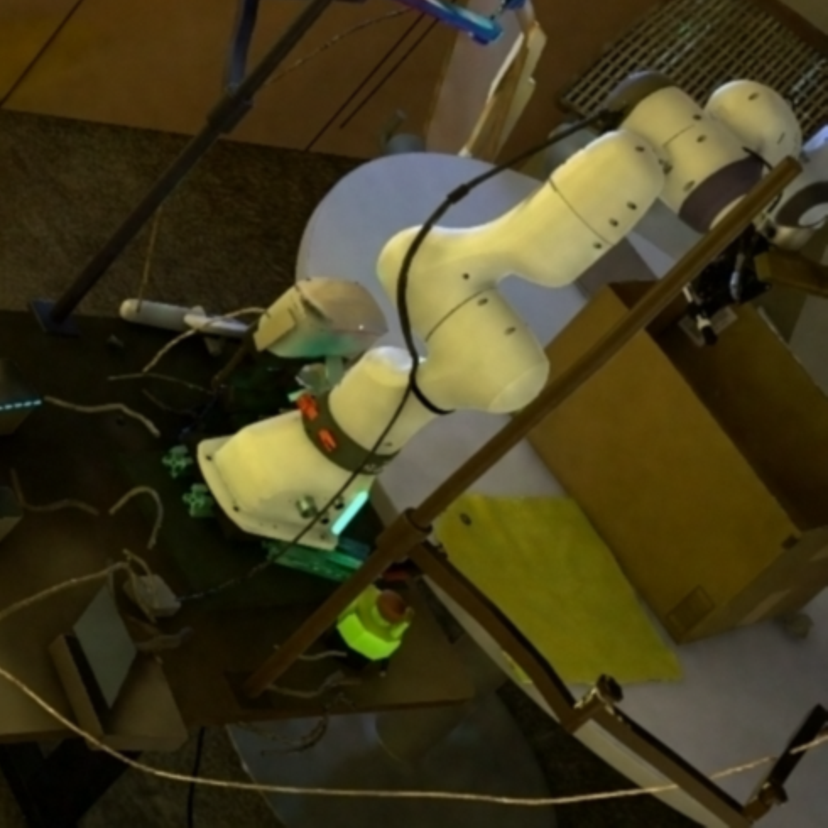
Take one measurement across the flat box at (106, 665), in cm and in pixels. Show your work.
Real size ≈ 16.9 cm
Edges: (85, 611), (141, 750)
Apparent size = √((141 − 85)² + (750 − 611)²) = 150 px
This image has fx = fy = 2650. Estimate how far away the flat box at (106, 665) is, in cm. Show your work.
Depth = focal length × real size / apparent size = 2650 × 16.9 / 150 = 298.6 cm
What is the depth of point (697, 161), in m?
3.098
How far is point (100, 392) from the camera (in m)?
3.308
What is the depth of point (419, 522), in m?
2.909
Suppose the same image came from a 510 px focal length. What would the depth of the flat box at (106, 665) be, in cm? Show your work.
Depth = focal length × real size / apparent size = 510 × 16.9 / 150 = 57.5 cm
